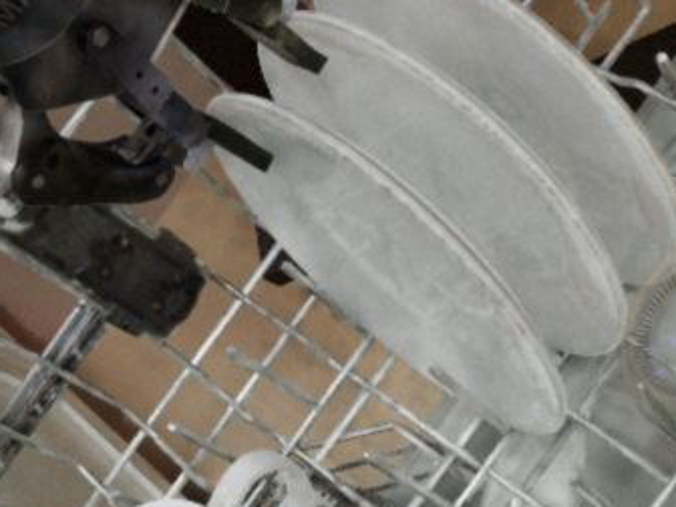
Q: Camera distance of the point at [155, 393], in cm? Answer in a sentence.
A: The range from the camera to the point at [155, 393] is 148 cm.
Q: Of the two, the point at [226, 457] and the point at [216, 7], which is closest to the camera? Answer in a sentence.
A: Of the point at [226, 457] and the point at [216, 7], nearest the camera position is the point at [216, 7].
Q: How far away from the viewer does the point at [401, 322] sit, in cm? Answer in a sentence.
A: The estimated depth of the point at [401, 322] from the camera is 63 cm.
Q: What's the depth of the point at [296, 290] in this frame, in cm? Answer in a sentence.
A: The distance between the camera and the point at [296, 290] comes out to 144 cm.
